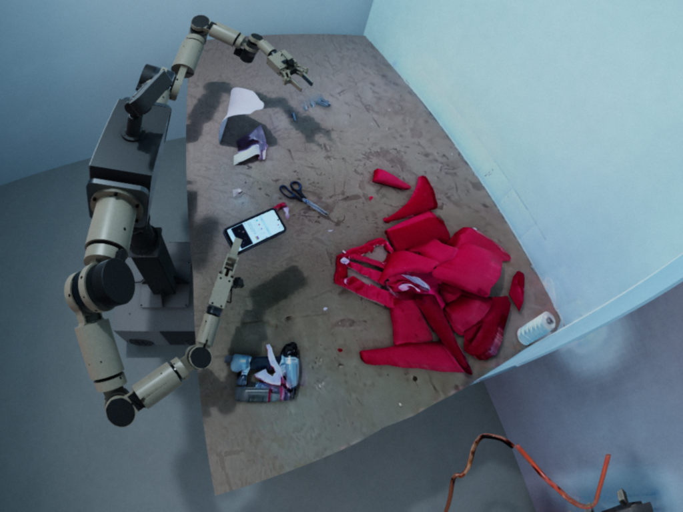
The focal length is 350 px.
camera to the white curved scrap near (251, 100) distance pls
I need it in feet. about 4.2 feet
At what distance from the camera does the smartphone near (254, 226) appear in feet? about 3.1 feet
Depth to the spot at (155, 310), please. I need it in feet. about 5.1 feet
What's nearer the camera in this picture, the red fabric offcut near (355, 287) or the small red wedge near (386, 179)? the red fabric offcut
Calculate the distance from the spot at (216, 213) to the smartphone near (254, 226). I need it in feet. about 1.2 feet
